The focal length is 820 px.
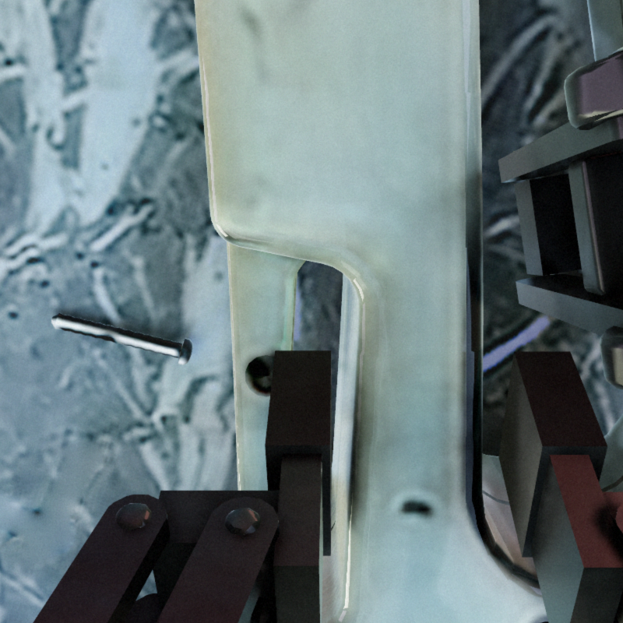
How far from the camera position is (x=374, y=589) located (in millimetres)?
98

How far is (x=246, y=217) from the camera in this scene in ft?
0.302

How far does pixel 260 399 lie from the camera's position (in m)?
0.114

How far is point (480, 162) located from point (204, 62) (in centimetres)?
3.3

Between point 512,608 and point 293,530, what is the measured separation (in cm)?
3.7

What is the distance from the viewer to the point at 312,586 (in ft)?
0.253

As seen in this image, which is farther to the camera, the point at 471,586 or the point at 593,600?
the point at 471,586

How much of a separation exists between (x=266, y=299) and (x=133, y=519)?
0.041m

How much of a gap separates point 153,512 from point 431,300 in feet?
0.123

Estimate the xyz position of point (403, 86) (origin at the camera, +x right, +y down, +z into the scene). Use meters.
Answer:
(0.010, -0.024, 0.088)

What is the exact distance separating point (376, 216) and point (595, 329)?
0.030m

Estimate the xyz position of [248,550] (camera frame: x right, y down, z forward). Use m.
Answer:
(-0.006, 0.022, 0.075)

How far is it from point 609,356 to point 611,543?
0.026 meters

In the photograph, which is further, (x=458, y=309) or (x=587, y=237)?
(x=458, y=309)

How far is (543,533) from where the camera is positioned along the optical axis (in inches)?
3.53

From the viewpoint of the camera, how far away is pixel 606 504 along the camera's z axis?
0.081 meters

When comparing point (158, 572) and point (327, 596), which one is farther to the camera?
point (327, 596)

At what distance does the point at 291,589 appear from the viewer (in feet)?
0.254

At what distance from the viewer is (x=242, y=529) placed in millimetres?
77

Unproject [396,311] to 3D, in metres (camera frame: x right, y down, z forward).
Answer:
(0.010, 0.000, 0.093)

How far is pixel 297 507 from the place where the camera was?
8.2 cm
